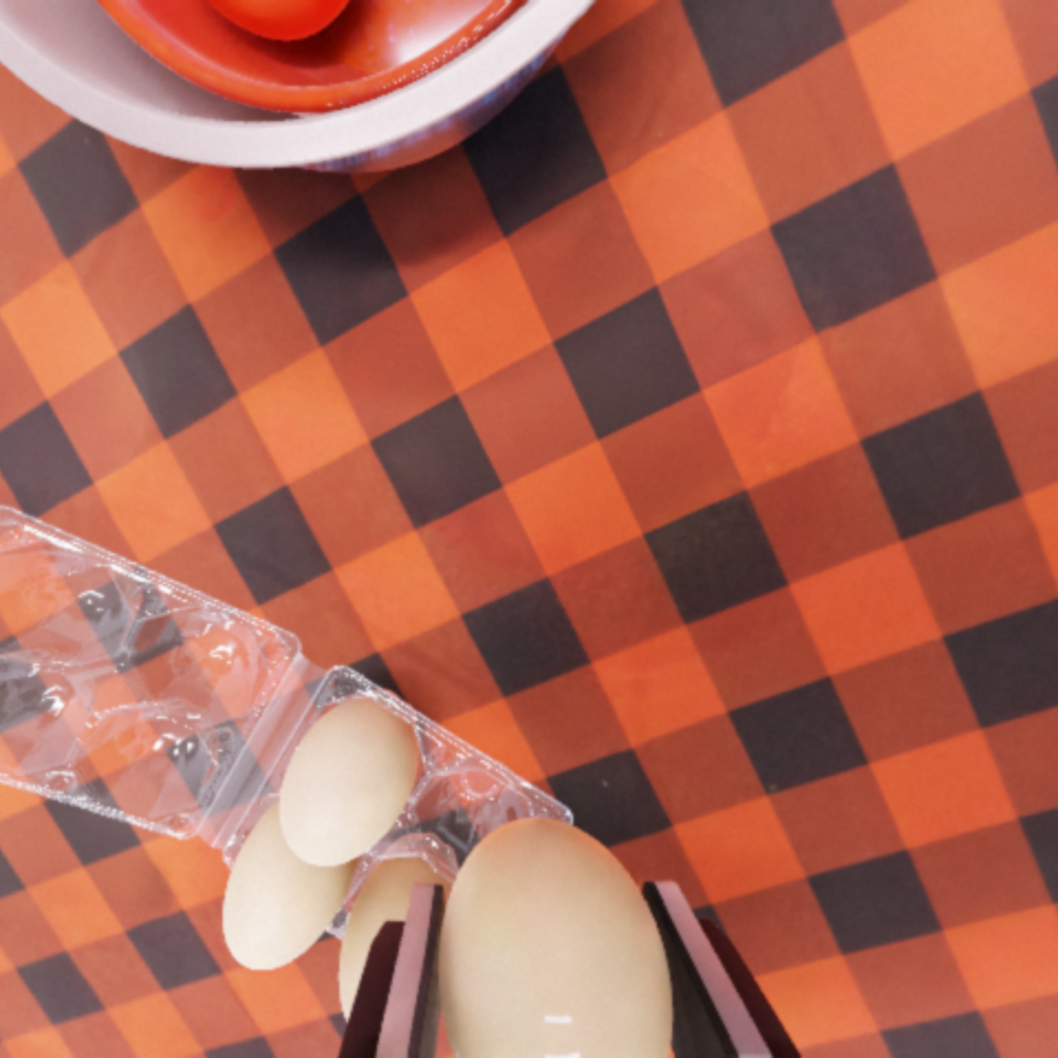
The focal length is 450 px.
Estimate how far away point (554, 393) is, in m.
0.171
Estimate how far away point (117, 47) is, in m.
0.130
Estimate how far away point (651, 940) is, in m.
0.078
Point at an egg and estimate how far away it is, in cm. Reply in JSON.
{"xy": [355, 739], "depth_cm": 15.1}
